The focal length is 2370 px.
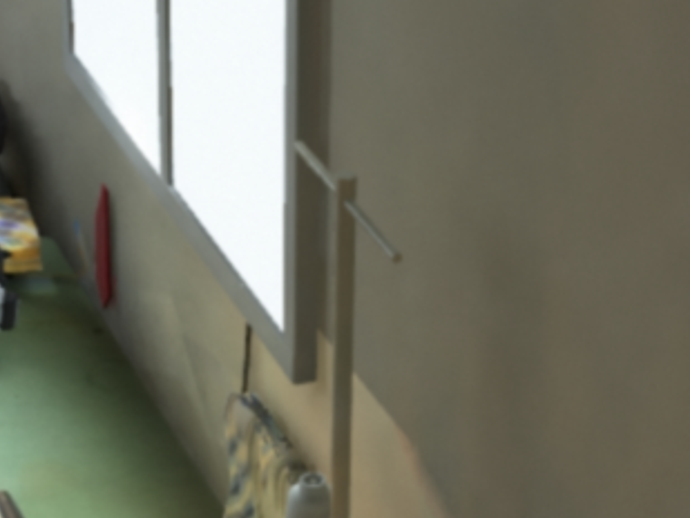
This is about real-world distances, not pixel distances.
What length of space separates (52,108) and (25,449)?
1.607ft

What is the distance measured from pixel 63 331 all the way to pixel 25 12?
411 mm

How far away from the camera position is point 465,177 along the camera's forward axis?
1763 millimetres

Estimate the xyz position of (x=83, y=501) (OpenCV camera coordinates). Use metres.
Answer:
(-0.271, 0.252, 2.491)

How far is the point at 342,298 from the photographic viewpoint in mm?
1800

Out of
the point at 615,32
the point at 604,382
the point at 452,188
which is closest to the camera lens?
the point at 615,32

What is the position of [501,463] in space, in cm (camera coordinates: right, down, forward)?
(11.8, 15.4, 179.1)

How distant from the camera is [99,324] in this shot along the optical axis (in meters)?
2.80

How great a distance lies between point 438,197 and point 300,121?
0.24 meters

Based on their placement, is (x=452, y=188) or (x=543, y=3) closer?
(x=543, y=3)

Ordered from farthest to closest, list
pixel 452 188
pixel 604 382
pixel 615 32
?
1. pixel 452 188
2. pixel 604 382
3. pixel 615 32

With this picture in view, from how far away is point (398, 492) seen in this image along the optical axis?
200.5 centimetres

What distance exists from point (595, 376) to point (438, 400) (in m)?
0.29

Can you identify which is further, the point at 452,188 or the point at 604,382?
the point at 452,188

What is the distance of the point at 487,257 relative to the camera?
1.75 m

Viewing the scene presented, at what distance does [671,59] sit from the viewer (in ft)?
4.73

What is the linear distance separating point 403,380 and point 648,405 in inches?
16.95

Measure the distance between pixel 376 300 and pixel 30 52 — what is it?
1076mm

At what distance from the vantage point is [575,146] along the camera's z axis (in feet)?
5.20

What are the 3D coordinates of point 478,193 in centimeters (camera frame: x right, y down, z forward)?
(9.9, -4.8, 174.5)

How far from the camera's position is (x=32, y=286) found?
2.87 m

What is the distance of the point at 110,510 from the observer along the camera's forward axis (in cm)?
247.9
